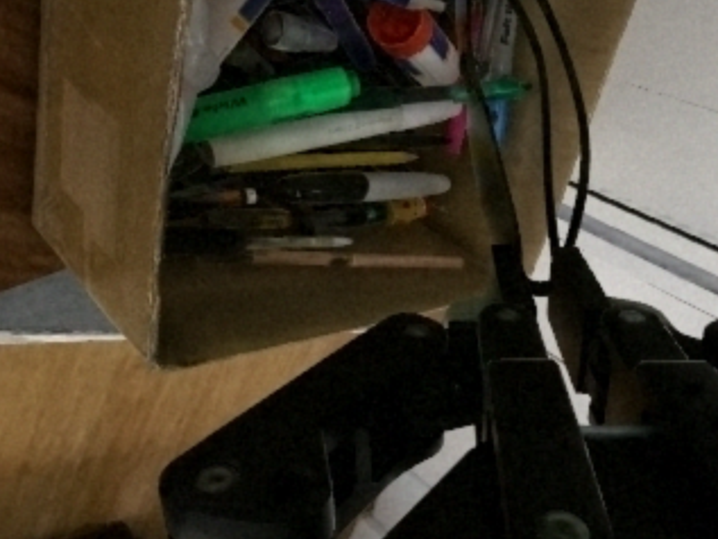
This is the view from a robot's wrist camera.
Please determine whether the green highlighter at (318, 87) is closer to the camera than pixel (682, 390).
No.
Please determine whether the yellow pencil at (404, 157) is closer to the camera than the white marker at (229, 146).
No.
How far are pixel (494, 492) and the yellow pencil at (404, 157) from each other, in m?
Roughly 0.264 m.
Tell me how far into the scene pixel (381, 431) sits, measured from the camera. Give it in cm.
Roughly 12.8 cm.
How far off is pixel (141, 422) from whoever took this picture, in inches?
Roughly 66.7 in.
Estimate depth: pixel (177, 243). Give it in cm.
Roughly 25.6 cm.
